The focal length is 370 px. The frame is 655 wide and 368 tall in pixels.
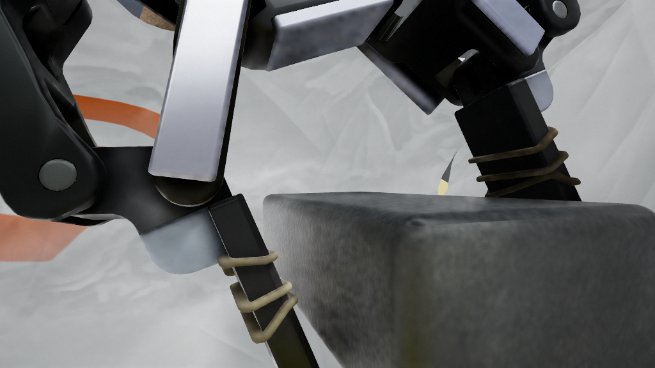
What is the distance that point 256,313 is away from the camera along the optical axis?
6.6 centimetres

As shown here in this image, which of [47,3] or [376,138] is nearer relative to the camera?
[47,3]

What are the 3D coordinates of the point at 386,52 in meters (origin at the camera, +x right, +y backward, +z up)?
(0.018, -0.112, 0.040)

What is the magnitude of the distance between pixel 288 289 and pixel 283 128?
0.144 m

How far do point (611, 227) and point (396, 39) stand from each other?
7.3 cm

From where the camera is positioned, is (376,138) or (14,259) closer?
(14,259)

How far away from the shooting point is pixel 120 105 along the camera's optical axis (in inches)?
6.32

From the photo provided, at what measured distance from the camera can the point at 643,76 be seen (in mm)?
95

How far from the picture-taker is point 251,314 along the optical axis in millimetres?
73

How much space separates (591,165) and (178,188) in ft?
0.388

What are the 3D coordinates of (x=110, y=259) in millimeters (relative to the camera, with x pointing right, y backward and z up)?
(-87, -148, -30)

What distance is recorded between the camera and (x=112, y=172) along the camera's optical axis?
65 mm

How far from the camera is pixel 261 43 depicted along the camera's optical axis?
0.079 m

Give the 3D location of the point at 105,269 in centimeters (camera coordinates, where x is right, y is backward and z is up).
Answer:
(-8.7, -14.4, -3.3)

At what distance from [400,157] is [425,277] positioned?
15.7 centimetres

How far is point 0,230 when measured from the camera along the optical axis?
14.0 cm

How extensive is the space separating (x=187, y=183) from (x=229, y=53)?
2.3 centimetres

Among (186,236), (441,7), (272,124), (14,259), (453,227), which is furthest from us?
(272,124)

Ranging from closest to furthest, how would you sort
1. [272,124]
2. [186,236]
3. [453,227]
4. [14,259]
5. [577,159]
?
[453,227] → [186,236] → [577,159] → [14,259] → [272,124]

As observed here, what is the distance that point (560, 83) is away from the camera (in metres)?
0.128

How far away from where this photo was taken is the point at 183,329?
12.1 cm

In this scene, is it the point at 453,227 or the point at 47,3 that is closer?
the point at 453,227
